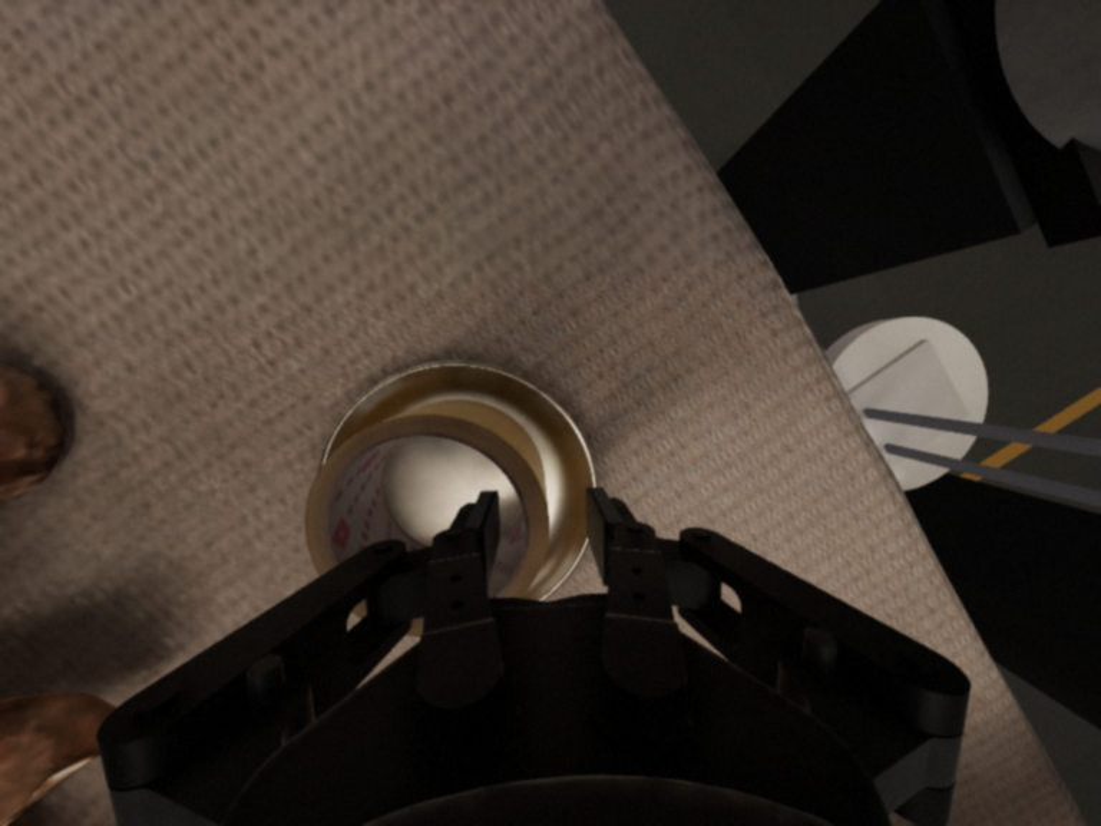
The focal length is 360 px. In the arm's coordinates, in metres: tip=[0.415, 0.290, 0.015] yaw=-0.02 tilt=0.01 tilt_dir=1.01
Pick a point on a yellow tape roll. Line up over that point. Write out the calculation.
Yellow tape roll: pixel (363, 509)
Spot straight below the gripper: (541, 481)
Offset right in the picture ≈ -0.082 m
Offset up in the picture ≈ -0.003 m
Picture right, in the arm's axes = (cos(yaw), sin(yaw)) = (cos(-0.02), sin(-0.02)) = (1.000, -0.020)
Picture up, in the arm's axes = (-sin(yaw), cos(yaw)) = (0.020, 1.000)
Move = offset right · picture right + offset up · picture up = -0.082 · (1.000, -0.020) + (-0.003) · (0.020, 1.000) = (-0.082, -0.001) m
Target = tip + move = (0.415, 0.290) + (-0.082, -0.001) = (0.333, 0.289) m
Length of the move = √((-0.082)² + (-0.001)²) = 0.082 m
Lined up before the move (within 0.02 m)? 0.082 ≥ 0.02, so no
